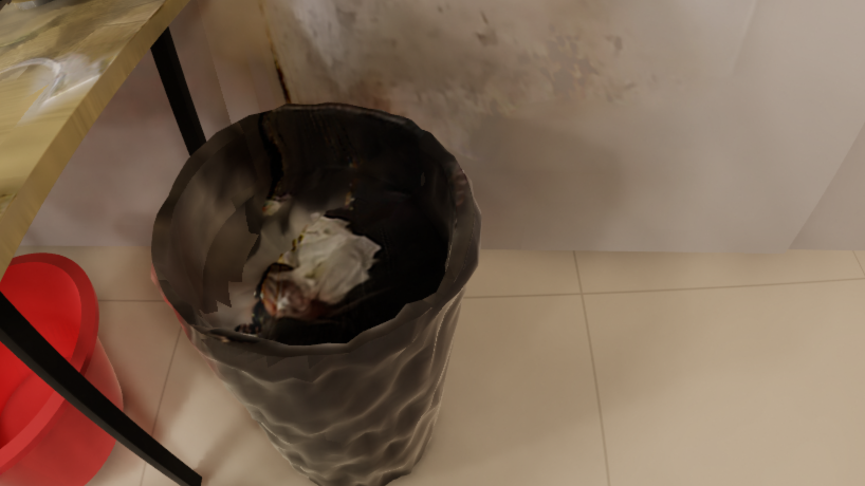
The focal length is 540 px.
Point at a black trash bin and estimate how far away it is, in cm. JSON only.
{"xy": [370, 223], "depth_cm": 74.4}
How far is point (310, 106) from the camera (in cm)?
76.0
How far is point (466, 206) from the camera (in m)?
0.59
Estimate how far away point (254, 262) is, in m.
0.69
